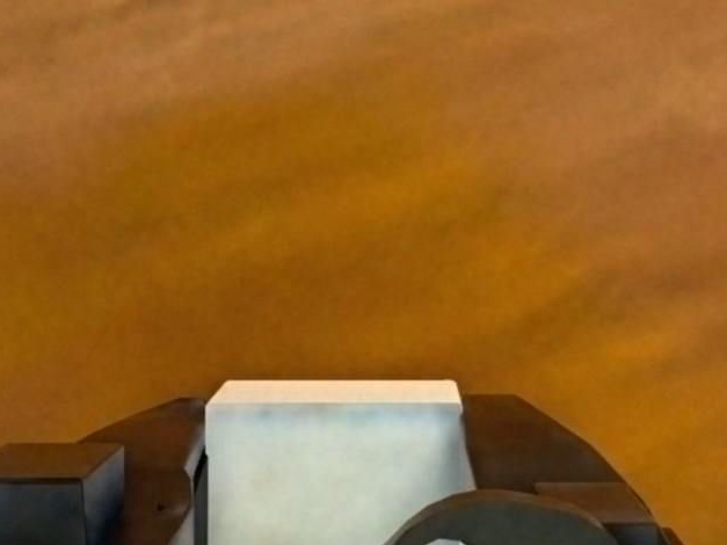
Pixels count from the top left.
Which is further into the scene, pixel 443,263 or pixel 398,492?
Pixel 443,263
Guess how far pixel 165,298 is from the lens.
17.8 cm
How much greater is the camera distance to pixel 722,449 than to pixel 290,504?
3.6 cm
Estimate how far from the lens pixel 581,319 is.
17.6 cm
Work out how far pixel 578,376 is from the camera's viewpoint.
17.6 cm
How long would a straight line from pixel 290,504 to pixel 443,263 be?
5.1 cm
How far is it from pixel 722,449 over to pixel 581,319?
2.9 cm
